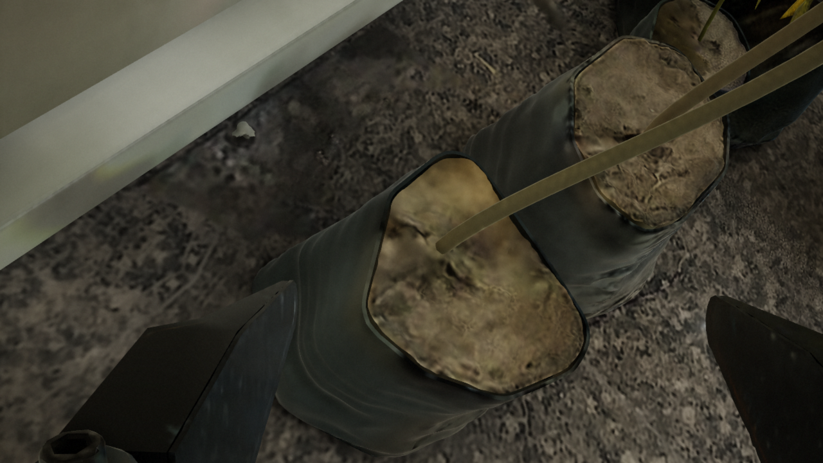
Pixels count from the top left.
The straight-line distance between the gripper tips and the plant bag seen at column 412, row 355 is 0.162 m.
From the hand's current position, the spot at column 310, row 279 is to the left.
The z-distance from the camera to the spot at column 310, row 279 is 0.351 m.
From the hand's current position, the spot at column 538, row 199 is to the right.
From the end effector fingertips to the spot at column 368, row 318 it is 0.163 m.
